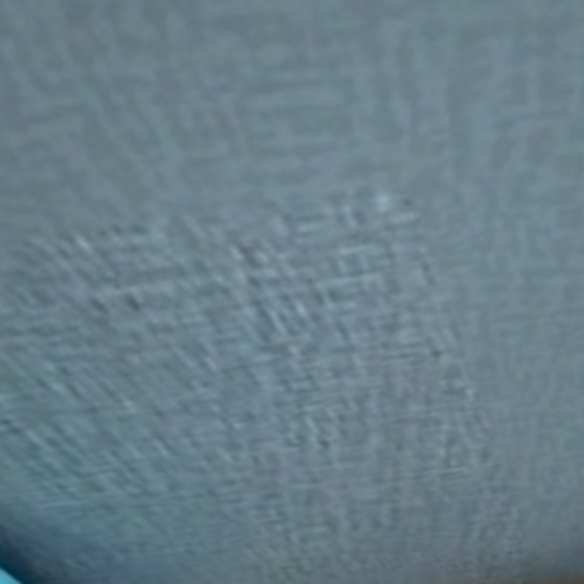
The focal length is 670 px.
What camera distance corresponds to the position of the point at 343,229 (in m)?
0.13

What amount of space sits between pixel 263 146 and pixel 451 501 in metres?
0.14

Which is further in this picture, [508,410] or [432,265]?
[508,410]

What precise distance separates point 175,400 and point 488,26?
0.11m

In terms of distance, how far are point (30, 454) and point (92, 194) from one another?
0.09m

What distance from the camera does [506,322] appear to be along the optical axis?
14.9 cm

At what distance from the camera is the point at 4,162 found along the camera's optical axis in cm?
12.0

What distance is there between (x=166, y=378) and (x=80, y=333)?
22 millimetres

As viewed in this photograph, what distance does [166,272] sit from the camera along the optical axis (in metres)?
0.14

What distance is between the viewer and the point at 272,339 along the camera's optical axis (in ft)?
0.50

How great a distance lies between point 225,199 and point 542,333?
0.08 metres

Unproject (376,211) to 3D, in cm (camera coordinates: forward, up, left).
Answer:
(12.7, 1.5, -1.6)

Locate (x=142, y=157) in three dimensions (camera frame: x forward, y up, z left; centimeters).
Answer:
(11.9, 2.1, 2.4)

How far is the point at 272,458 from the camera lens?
18.7 centimetres

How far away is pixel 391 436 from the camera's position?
0.18 metres

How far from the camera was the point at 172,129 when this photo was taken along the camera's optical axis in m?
0.12

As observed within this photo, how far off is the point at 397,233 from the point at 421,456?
85mm

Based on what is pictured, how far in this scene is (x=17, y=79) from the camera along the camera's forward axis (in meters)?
0.11

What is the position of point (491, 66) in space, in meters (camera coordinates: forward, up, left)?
(0.108, 0.035, -0.032)
